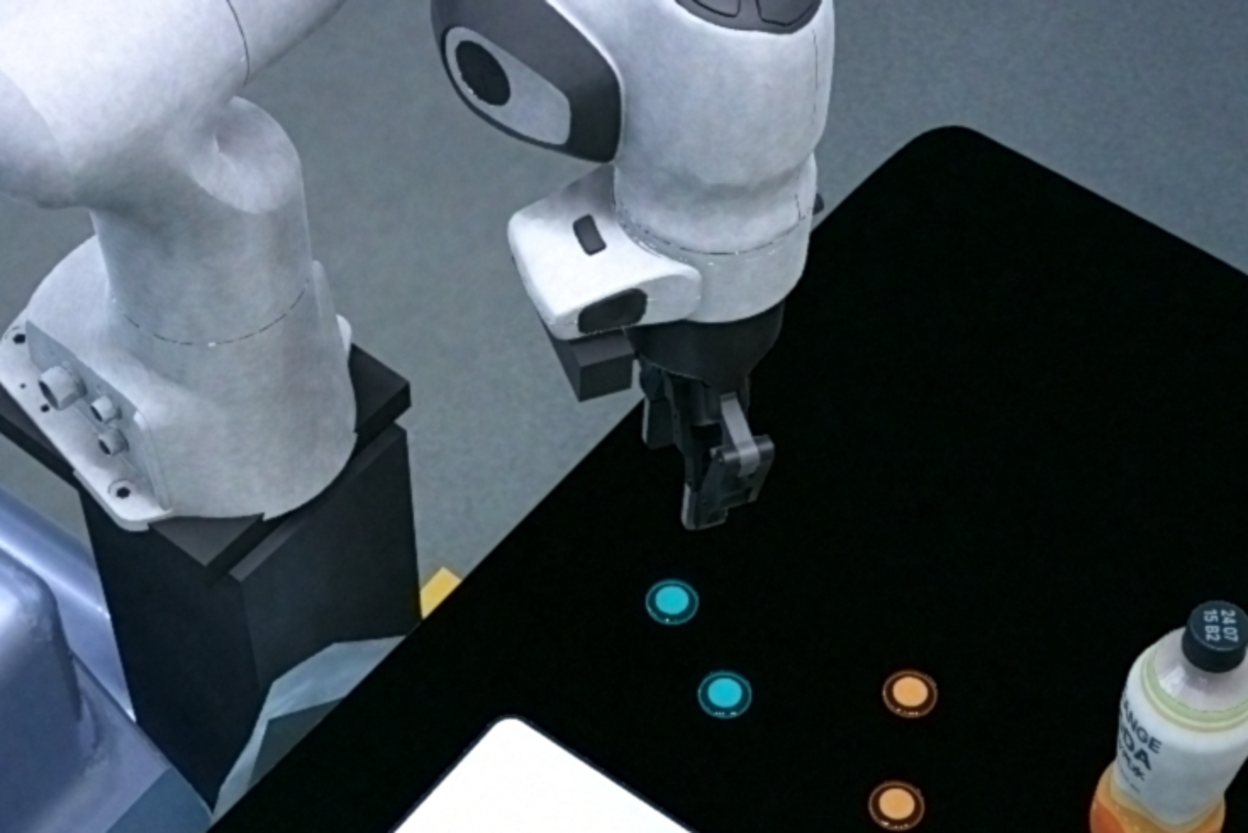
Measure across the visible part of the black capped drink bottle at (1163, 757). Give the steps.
Actual size ≈ 5.7 cm
Edges: (1117, 744), (1234, 778)
Size in pixels = √((1234 - 1117)² + (778 - 744)²) = 122 px
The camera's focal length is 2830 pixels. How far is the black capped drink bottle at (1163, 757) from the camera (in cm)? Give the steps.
Depth = focal length · actual size / size in pixels = 2830 · 5.7 / 122 = 132.2 cm
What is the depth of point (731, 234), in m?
1.208
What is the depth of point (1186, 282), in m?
1.689
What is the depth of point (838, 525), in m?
1.603
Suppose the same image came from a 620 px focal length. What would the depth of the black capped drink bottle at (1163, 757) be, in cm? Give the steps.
Depth = focal length · actual size / size in pixels = 620 · 5.7 / 122 = 29.0 cm
